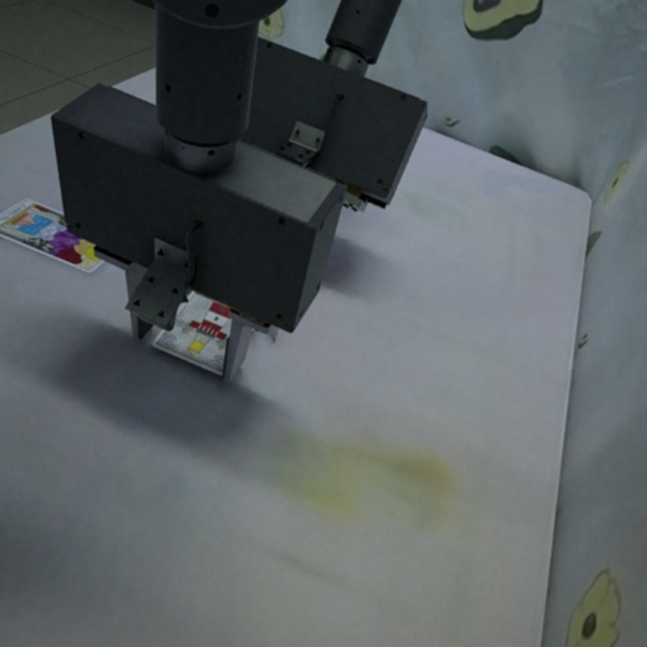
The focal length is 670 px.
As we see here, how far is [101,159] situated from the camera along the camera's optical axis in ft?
1.185

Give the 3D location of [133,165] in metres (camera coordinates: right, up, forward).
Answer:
(-0.100, 0.084, 0.355)

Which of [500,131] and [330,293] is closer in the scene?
[330,293]

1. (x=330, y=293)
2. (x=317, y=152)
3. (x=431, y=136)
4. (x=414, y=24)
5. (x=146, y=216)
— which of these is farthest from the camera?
(x=431, y=136)

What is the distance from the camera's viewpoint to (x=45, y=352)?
0.461 metres

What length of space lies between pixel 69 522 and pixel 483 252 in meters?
0.500

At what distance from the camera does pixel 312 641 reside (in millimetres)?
354

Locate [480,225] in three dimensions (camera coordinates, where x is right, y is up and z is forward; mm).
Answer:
(178, 110, 759)

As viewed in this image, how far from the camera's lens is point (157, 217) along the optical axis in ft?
1.229

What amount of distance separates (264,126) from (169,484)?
0.301 m

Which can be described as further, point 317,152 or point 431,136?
point 431,136

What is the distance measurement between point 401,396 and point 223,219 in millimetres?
224

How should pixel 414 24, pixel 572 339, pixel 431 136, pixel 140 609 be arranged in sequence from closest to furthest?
1. pixel 140 609
2. pixel 572 339
3. pixel 414 24
4. pixel 431 136

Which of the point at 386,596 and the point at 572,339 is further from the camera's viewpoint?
the point at 572,339

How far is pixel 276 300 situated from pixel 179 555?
15.2cm

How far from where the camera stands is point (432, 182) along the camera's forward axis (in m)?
0.814

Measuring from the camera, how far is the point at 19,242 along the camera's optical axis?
54.0cm

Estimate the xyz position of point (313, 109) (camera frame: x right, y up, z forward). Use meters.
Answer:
(-0.008, 0.173, 0.544)

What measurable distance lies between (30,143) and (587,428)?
0.569m

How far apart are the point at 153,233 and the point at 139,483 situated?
0.149 metres

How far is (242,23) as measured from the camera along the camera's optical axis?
21.7 centimetres

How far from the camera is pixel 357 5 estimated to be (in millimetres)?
533

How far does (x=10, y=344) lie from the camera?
18.05 inches
